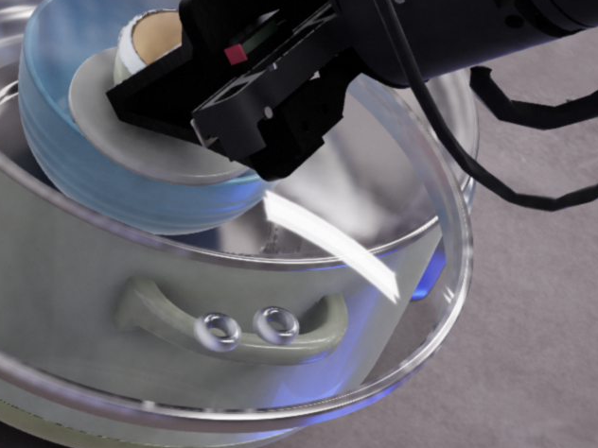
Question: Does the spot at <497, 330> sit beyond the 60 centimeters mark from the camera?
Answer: yes

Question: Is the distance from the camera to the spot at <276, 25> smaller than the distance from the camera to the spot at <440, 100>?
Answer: yes

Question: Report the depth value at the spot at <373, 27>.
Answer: 63.3 centimeters

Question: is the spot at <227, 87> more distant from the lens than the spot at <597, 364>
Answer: no

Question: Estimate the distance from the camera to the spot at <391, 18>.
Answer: 57.8 centimeters

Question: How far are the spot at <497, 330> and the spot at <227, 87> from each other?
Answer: 38.7 centimeters

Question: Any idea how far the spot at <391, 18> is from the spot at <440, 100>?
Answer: 29.6 centimeters

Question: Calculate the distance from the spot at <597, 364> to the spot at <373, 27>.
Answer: 39.0 centimeters

